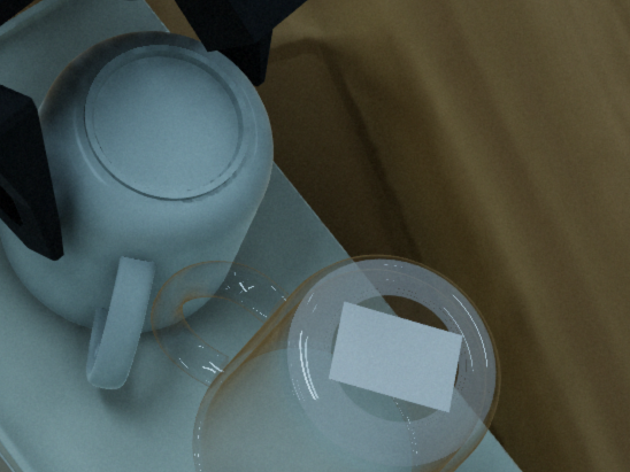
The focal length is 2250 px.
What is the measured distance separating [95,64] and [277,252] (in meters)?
0.111

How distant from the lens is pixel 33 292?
0.715 m

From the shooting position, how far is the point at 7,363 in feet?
2.325

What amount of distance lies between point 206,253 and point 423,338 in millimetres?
76

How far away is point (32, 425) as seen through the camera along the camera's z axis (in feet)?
2.308

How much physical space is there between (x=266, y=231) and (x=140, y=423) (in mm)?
81

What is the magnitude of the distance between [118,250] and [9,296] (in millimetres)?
66

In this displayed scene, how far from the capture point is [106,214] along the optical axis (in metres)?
0.657

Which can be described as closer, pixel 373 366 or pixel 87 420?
pixel 373 366

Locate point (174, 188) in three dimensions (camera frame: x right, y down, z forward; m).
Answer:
(-0.041, -0.014, 0.659)

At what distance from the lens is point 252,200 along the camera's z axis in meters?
0.672

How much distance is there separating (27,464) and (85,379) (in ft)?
0.121

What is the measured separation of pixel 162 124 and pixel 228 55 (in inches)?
2.18

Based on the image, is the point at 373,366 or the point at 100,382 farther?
the point at 100,382

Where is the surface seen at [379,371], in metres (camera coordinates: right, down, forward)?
(0.018, 0.038, 0.635)

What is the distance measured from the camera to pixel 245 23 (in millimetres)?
559

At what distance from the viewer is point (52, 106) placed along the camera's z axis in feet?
2.184

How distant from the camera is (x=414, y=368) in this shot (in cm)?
63.8

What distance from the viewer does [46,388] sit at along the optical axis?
70.9 cm

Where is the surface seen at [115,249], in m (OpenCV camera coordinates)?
(-0.059, 0.004, 0.667)

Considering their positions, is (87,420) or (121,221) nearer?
(121,221)
